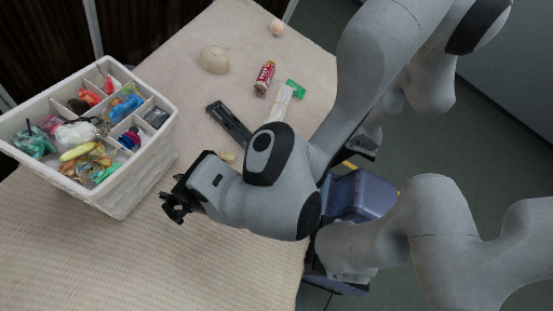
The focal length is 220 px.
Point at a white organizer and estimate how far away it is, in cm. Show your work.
Pixel: (124, 183)
Edges: (41, 92), (157, 180)
Size in the image = √((157 − 41)² + (180 − 92)²) = 146 px
True size ≈ 28.3 cm
Depth = focal length × true size / size in the image = 220 × 28.3 / 146 = 42.6 cm
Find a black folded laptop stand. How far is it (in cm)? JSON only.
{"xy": [237, 135], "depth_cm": 69.5}
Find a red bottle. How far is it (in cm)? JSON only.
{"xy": [259, 86], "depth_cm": 79.4}
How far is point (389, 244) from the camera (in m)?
0.472
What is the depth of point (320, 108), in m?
0.945
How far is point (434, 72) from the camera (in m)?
0.561
